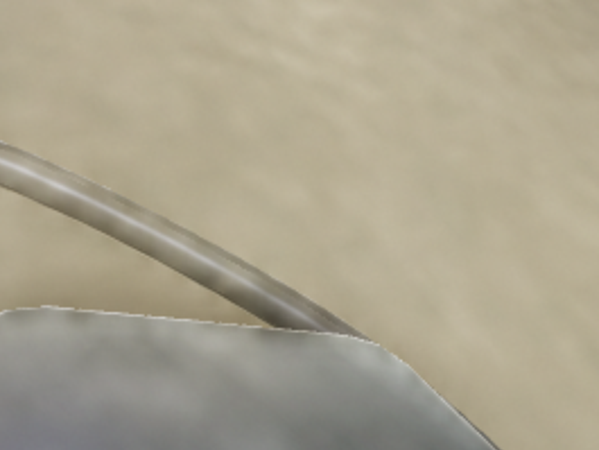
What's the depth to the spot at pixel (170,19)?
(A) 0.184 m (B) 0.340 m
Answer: A
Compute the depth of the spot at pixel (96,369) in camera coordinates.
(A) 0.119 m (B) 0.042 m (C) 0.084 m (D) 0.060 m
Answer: C
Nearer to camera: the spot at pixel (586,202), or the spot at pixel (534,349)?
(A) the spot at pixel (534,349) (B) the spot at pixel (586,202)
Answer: A
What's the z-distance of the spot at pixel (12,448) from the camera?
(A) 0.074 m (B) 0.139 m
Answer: A
